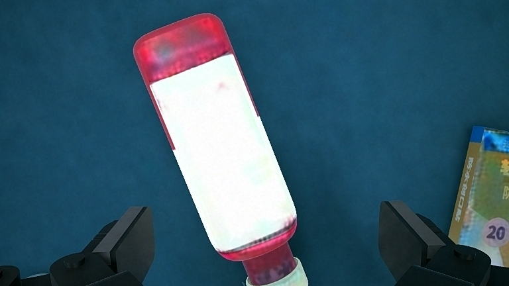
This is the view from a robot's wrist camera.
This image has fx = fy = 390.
The bottle at pixel x=205, y=131: how wide? -> 5.6 cm
Let me know the length of the bottle at pixel x=205, y=131. -> 16.9 cm
